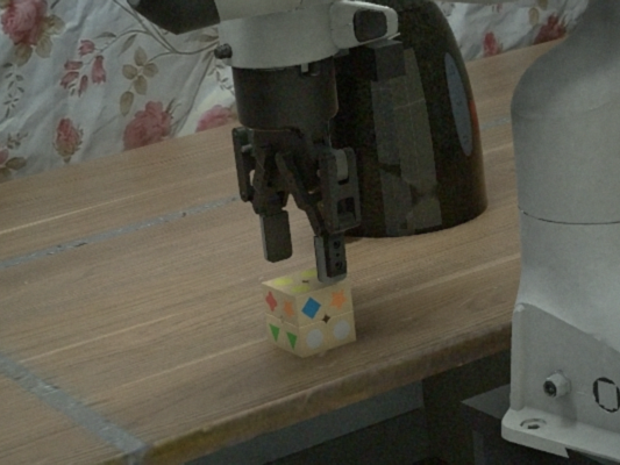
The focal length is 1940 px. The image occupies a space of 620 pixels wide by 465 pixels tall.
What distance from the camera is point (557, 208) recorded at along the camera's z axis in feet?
4.008

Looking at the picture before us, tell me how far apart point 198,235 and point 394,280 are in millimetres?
253

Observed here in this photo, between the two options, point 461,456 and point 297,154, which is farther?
point 461,456

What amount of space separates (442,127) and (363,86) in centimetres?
7.9

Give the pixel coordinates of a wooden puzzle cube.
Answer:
[299, 330]

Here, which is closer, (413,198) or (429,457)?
(413,198)

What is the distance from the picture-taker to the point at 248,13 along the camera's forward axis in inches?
50.95

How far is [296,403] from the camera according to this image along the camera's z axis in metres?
1.402

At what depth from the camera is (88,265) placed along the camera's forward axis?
1738mm

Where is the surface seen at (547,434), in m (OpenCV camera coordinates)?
(0.151, 0.128, 1.238)

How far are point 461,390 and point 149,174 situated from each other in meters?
1.320

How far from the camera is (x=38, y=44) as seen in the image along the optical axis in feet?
6.624

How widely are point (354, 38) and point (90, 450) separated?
35.4 cm

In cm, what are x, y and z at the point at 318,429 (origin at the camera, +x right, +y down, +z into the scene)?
(1.3, 32.6, 321.4)

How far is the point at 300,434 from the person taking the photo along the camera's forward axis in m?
3.196

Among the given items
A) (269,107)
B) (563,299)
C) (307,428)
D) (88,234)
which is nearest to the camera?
(563,299)

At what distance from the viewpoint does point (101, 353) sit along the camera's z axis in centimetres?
151.7

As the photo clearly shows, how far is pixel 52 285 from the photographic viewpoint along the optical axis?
169.5 centimetres
